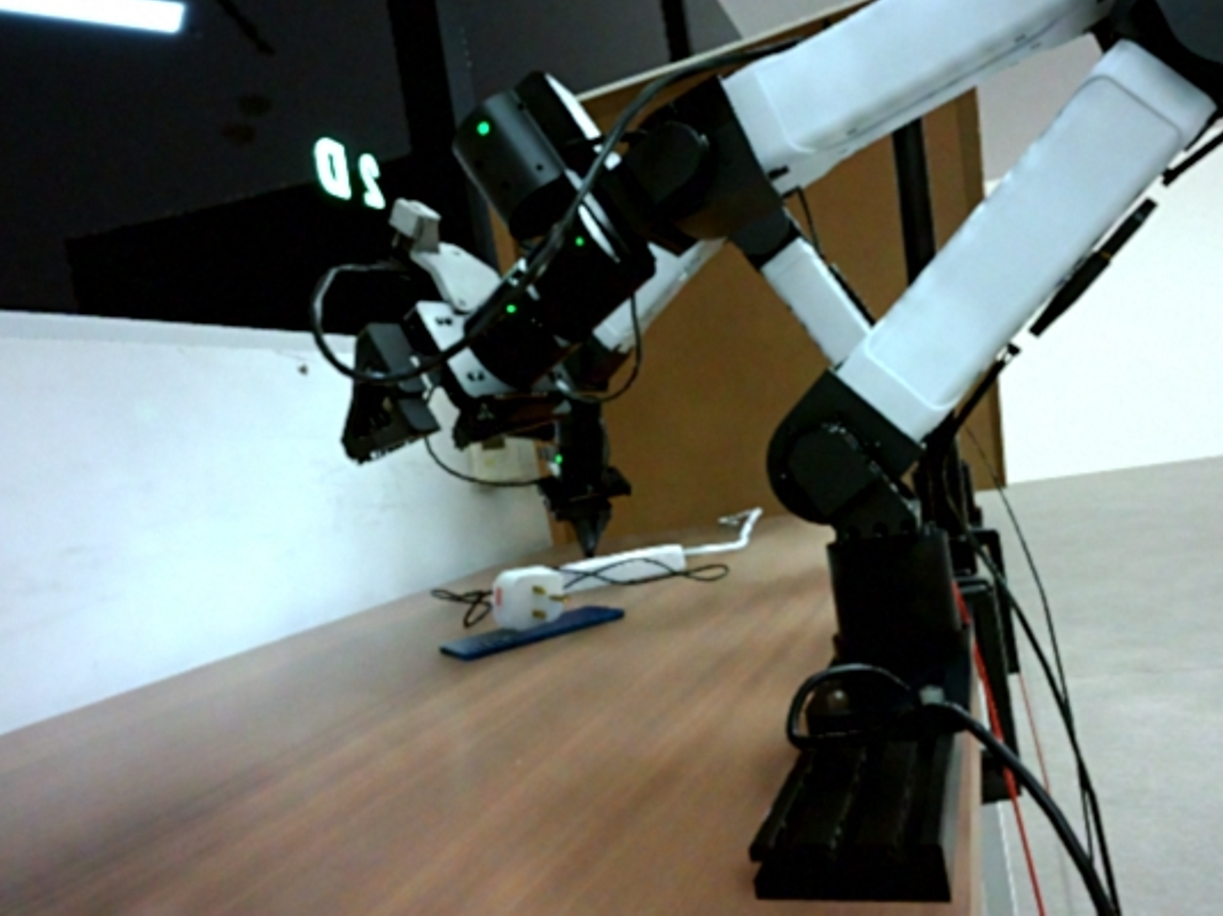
For the white charger plug adapter near [528, 600], the width is 6 centimeters.
